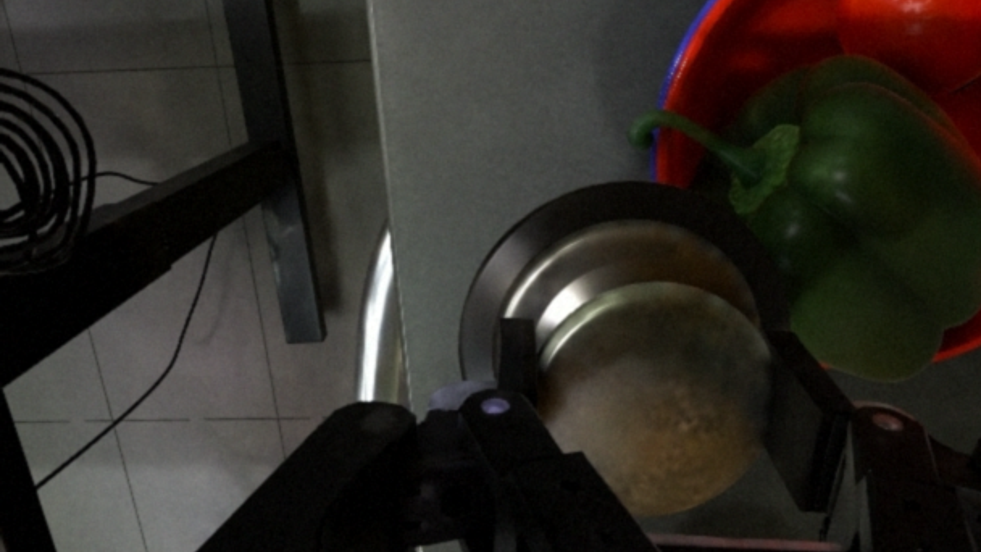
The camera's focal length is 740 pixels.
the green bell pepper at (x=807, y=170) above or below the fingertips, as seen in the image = above
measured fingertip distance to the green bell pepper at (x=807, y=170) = 64 mm
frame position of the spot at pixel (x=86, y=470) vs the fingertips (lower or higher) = lower
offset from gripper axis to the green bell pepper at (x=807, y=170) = right by 43 mm, then up by 37 mm
